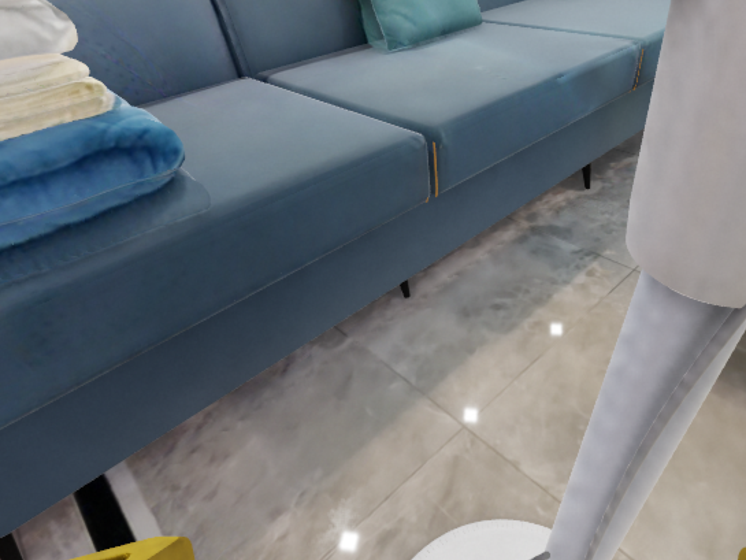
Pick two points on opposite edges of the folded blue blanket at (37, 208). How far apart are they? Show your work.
Actual size ~ 14.4 cm
Edges: (11, 138), (59, 264)
Apparent size = sqrt((59 - 11)**2 + (264 - 138)**2) = 135 px
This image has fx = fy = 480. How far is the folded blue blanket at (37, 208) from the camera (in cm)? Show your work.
Depth = focal length * actual size / apparent size = 480 * 14.4 / 135 = 51.2 cm
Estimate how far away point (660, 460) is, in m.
0.21
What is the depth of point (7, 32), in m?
0.48
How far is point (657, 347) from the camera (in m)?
0.17
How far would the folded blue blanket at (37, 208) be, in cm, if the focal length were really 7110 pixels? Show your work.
Depth = focal length * actual size / apparent size = 7110 * 14.4 / 135 = 758.4 cm
